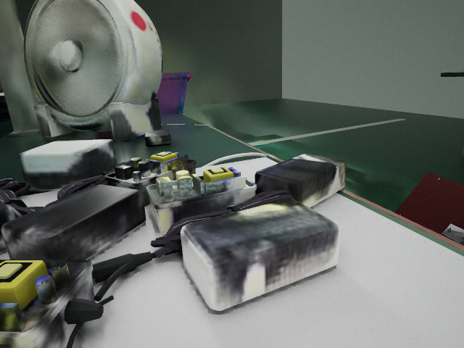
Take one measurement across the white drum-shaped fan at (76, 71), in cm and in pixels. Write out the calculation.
Physical size ≈ 23.2 cm
Edge pixels: (26, 71), (162, 71)
Size in pixels = 162 - 26 = 136 px
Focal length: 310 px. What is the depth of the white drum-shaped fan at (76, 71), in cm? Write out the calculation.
Distance from the camera = focal length · physical size / size in pixels = 310 · 23.2 / 136 = 52.9 cm
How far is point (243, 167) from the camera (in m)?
0.326
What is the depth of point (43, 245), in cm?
15.0
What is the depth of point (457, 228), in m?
0.369
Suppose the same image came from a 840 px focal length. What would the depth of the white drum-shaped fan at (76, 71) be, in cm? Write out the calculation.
Distance from the camera = focal length · physical size / size in pixels = 840 · 23.2 / 136 = 143.3 cm
